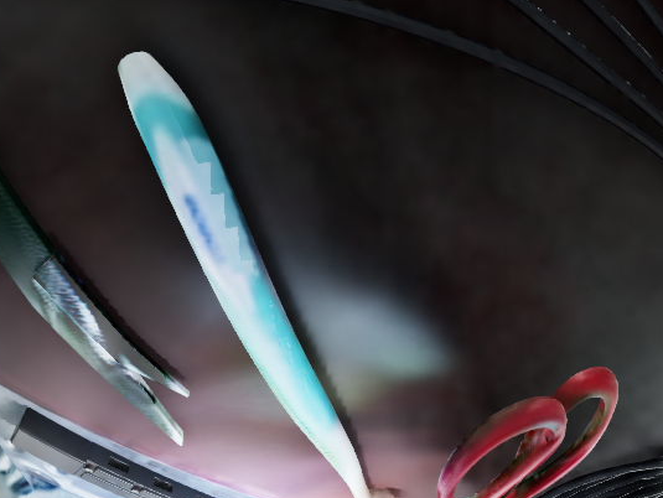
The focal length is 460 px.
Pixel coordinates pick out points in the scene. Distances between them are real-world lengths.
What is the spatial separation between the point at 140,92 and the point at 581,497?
0.835 ft

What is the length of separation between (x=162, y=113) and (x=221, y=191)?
2.0 centimetres

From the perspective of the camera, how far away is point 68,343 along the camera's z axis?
123 mm

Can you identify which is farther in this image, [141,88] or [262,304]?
[262,304]

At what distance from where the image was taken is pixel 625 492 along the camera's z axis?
187 mm

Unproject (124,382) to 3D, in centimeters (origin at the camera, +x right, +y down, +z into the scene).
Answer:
(-6.7, 4.2, 13.3)

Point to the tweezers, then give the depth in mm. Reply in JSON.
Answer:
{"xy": [31, 271], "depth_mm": 108}

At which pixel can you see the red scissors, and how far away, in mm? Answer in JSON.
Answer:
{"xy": [590, 383], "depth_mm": 113}

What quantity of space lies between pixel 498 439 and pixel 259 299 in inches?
2.79

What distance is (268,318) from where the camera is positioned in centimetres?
10.9

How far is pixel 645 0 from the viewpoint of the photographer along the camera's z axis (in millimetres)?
78

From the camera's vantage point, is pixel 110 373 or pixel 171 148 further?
pixel 110 373

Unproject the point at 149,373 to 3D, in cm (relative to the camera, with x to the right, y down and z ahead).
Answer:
(-5.6, 3.7, 12.8)

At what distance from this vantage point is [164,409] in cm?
14.4

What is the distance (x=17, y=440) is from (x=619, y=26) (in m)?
0.242

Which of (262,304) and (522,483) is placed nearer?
(262,304)

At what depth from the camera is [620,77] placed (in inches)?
3.49

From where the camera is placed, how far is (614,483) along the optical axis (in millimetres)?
188

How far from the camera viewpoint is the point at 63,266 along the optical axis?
0.347 ft

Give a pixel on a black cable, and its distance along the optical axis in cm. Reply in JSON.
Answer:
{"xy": [326, 0], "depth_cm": 7.9}
